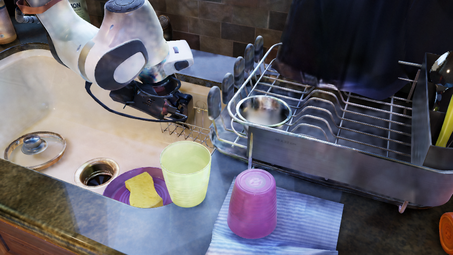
**Question:** Is the yellow green plastic cup seen at column 179, row 176 more than 42 millimeters in width? True or false?
**Answer:** True

**Question:** How long is the yellow green plastic cup seen at column 179, row 176, as best you can tell? (Unit: millimeters)
**Answer:** Around 105 millimeters long.

**Question:** Judging from the image, how far is the sink stopper seen at column 40, row 155 from the yellow green plastic cup seen at column 179, row 176? (Unit: millimeters)
**Answer:** Around 618 millimeters, point to point.

